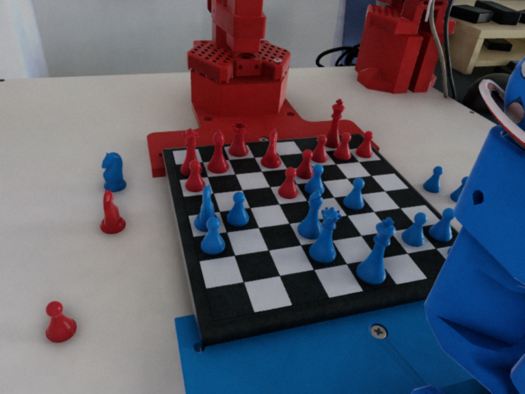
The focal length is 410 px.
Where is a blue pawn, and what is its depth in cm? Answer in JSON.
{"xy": [356, 200], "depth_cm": 29.5}
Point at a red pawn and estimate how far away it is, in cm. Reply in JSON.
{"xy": [363, 152], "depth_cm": 35.7}
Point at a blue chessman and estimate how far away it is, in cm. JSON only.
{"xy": [323, 256], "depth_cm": 25.0}
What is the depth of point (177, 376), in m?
0.204
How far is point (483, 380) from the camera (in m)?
0.138
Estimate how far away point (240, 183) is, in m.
0.312
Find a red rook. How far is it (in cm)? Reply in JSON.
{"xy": [233, 150], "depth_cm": 34.2}
